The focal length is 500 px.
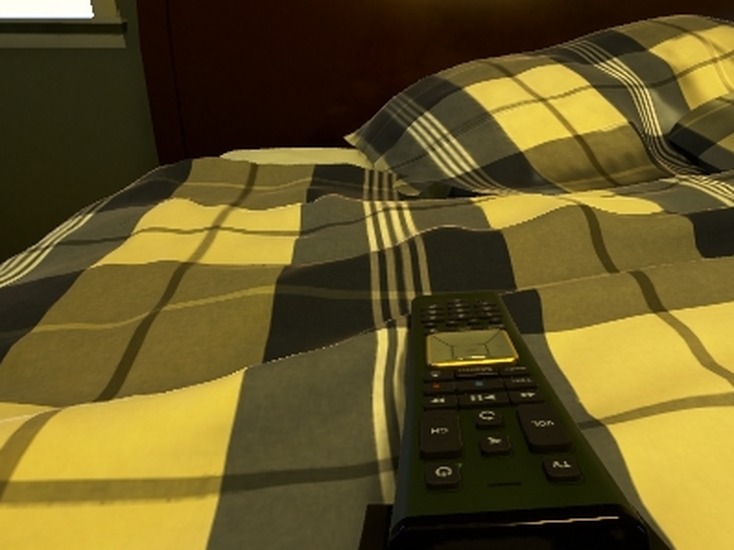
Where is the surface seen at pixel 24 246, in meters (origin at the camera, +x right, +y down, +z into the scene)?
(-1.047, -0.101, 1.669)

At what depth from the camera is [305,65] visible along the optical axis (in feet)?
3.14

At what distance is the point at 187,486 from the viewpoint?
0.21 m

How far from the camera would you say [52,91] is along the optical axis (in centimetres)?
144.5

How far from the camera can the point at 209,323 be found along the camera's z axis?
0.30 metres

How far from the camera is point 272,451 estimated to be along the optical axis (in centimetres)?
21.9

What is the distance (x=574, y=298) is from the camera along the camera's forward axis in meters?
0.29

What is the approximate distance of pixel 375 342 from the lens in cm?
25.4

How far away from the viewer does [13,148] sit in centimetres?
152.8

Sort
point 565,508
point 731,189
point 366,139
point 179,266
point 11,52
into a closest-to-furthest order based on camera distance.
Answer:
point 565,508
point 179,266
point 731,189
point 366,139
point 11,52

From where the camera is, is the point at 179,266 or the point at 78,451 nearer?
the point at 78,451

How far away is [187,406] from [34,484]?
0.169 ft

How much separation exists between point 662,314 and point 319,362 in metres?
0.21

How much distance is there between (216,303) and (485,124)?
1.552 ft

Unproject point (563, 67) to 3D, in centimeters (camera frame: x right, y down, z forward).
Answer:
(29.4, -31.0, 68.7)

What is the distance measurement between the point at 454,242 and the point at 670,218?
6.79 inches
